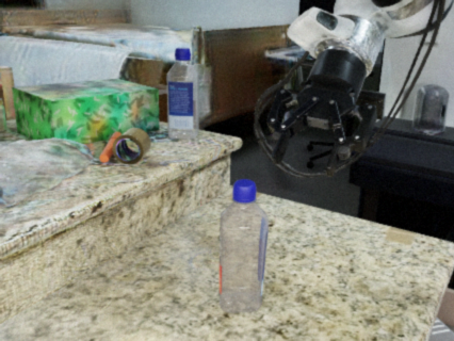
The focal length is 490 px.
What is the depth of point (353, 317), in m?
0.675
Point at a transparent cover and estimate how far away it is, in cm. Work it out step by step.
Position in the image: (431, 99)
Endpoints: (428, 132), (435, 84)
Size in the image = √((435 - 428)² + (132 - 84)²) = 49 px
Real size ≈ 17.6 cm
Depth = focal length · real size / size in the image = 490 · 17.6 / 49 = 176.0 cm
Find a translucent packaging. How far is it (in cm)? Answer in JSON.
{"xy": [33, 157], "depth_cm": 75.7}
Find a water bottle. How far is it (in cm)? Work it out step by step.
Position in the image: (187, 81)
Endpoints: (183, 61), (183, 138)
Size in the image = 138 - 61 = 77 px
Real size ≈ 15.5 cm
Depth = focal length · real size / size in the image = 490 · 15.5 / 77 = 98.6 cm
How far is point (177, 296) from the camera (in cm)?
69.7
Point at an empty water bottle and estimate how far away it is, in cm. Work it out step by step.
Position in the image: (242, 223)
Endpoints: (219, 255), (265, 256)
Size in the image = √((265 - 219)² + (256 - 255)²) = 46 px
Real size ≈ 5.9 cm
Depth = focal length · real size / size in the image = 490 · 5.9 / 46 = 62.8 cm
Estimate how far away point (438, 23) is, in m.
0.641
